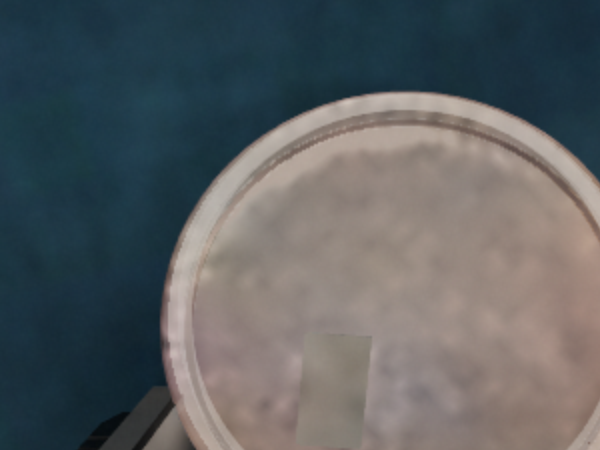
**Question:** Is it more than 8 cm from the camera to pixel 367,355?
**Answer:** yep

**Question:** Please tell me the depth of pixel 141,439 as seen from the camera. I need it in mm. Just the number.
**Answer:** 122

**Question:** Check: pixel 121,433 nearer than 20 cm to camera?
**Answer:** yep

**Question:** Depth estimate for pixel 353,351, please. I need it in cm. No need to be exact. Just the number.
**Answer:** 13

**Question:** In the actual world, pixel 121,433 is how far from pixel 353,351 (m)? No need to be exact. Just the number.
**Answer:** 0.04

